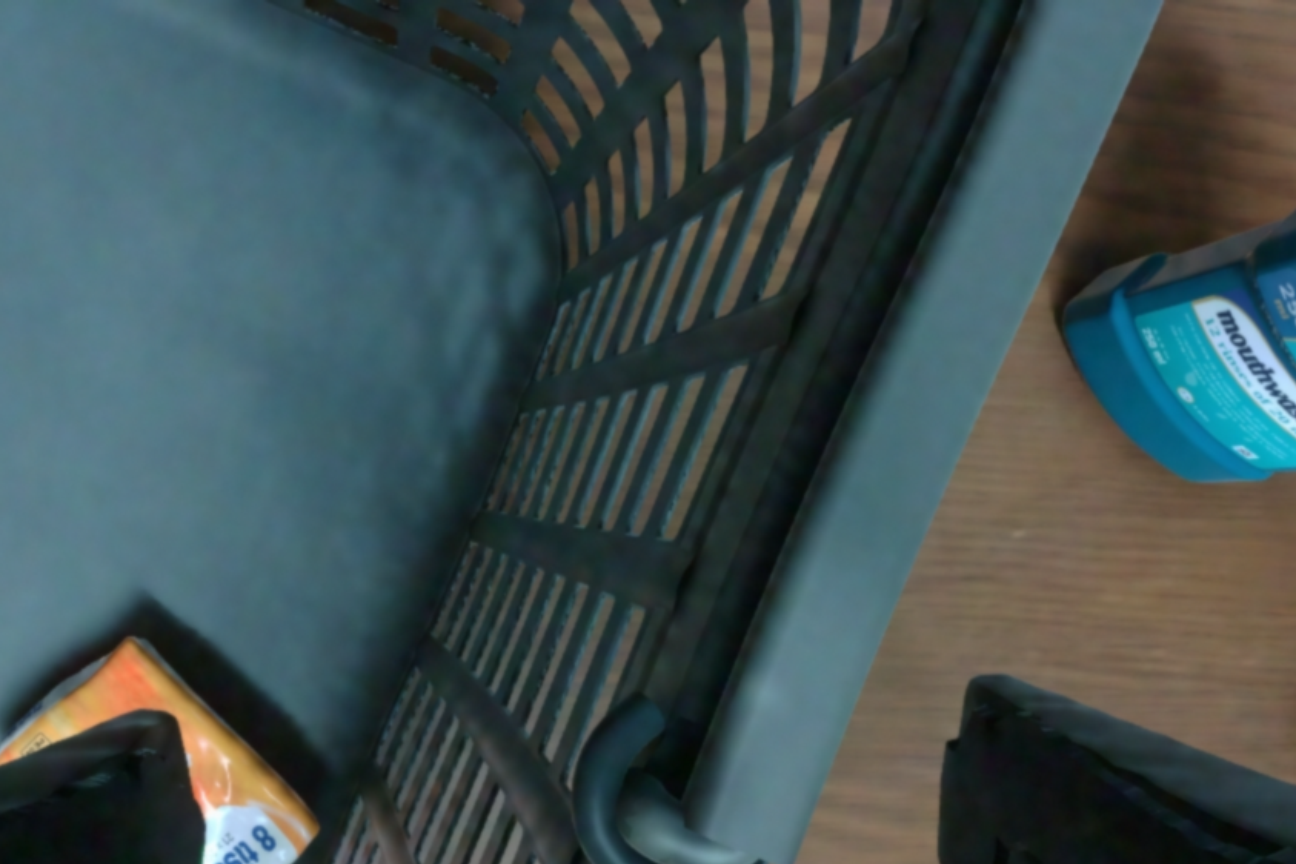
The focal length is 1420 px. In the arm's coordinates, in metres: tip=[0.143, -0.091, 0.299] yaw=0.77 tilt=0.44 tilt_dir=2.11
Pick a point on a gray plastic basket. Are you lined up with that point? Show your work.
Gray plastic basket: pixel (171, 251)
Spot straight below the gripper: (448, 585)
Error right in the picture ≈ -0.076 m
Error up in the picture ≈ 0.093 m
Picture right, in the arm's axes = (cos(yaw), sin(yaw)) = (cos(0.77), sin(0.77)) = (0.718, 0.696)
Picture up, in the arm's axes = (-sin(yaw), cos(yaw)) = (-0.696, 0.718)
Move = error right × picture right + error up × picture up = -0.076 × (0.718, 0.696) + 0.093 × (-0.696, 0.718) = (-0.119, 0.014) m
Target = tip + move = (0.143, -0.091) + (-0.119, 0.014) = (0.024, -0.077) m
Distance to move = √((-0.119)² + 0.014²) = 0.120 m
Lined up (within 0.02 m)? 0.120 ≥ 0.02, so no
